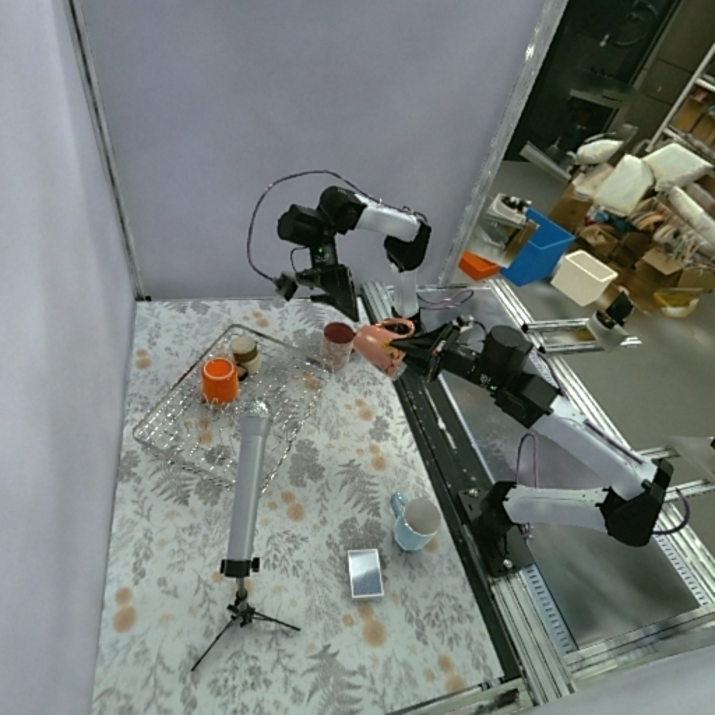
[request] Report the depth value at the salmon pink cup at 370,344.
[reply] 81.7 centimetres
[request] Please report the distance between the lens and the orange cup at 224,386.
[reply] 104.0 centimetres
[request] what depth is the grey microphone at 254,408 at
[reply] 61.0 centimetres
